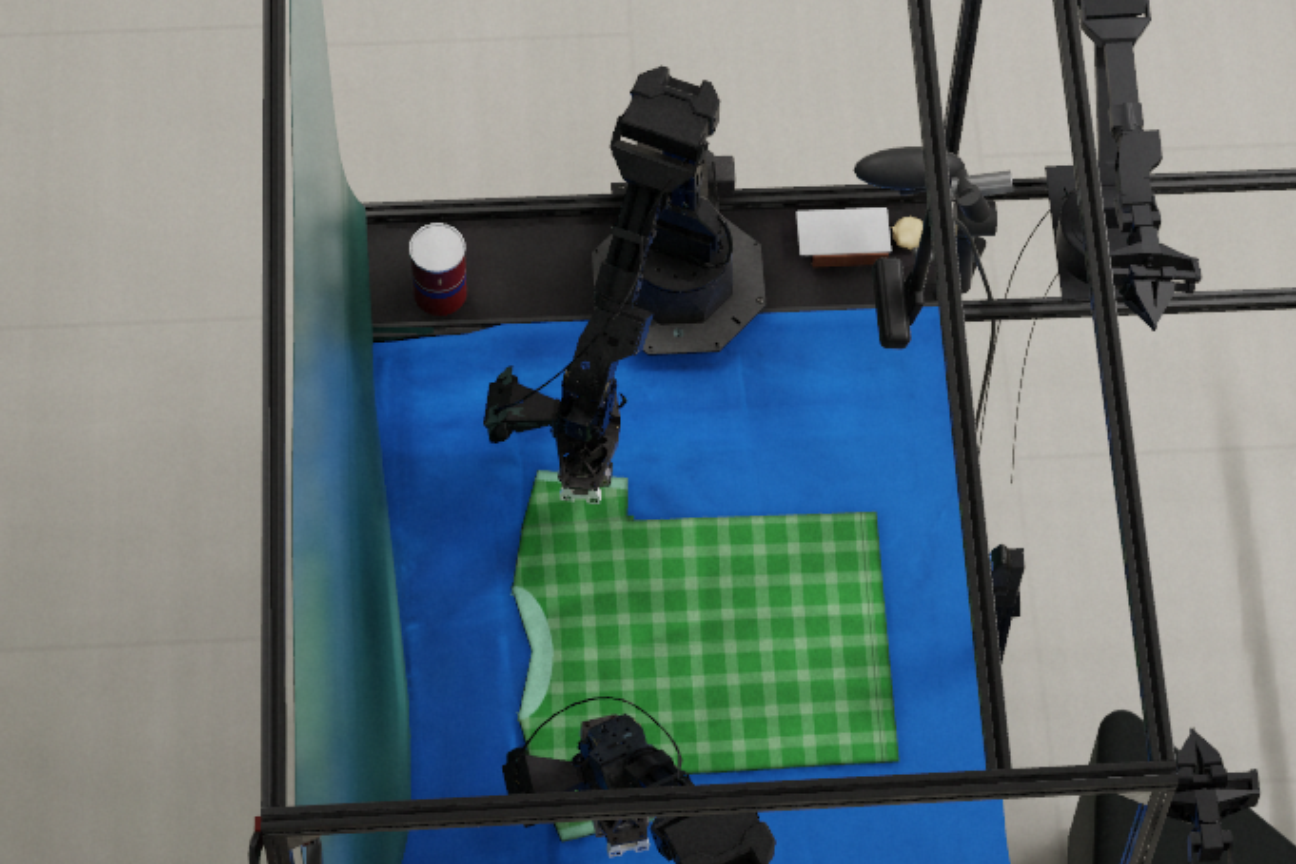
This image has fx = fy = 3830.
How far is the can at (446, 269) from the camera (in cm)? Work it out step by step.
Actual size ≈ 6.5 cm
Edges: (411, 269), (466, 269)
Size in the image = 466 - 411 = 55 px
Distance from the camera = focal length * actual size / size in the image = 3830 * 6.5 / 55 = 452.6 cm
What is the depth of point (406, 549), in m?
4.444
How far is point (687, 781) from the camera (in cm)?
388.8
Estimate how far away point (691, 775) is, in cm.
430.9
